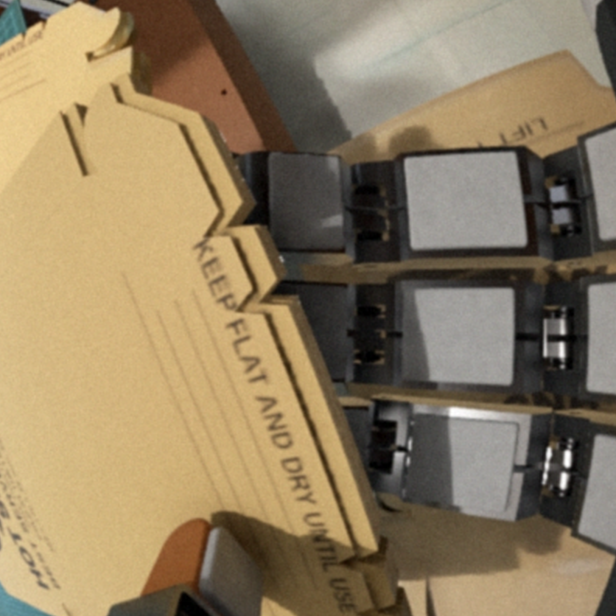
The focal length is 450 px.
<question>How far away does the flat tan cardboard box at pixel 137,399 sit from the point where this was shot? In cm, please.</question>
<answer>approximately 12.3 cm</answer>
<question>Which one is more in the foreground, the spot at pixel 184,559 or the spot at pixel 321,252?</question>
<answer>the spot at pixel 184,559</answer>
<question>What is the true 3D distance from the flat tan cardboard box at pixel 137,399 to the spot at pixel 399,374? In cm, please.</question>
<answer>approximately 7.7 cm</answer>
<question>Could you estimate how far the spot at pixel 399,374 is from the camera? In cm, please.</question>
<answer>approximately 13.1 cm</answer>
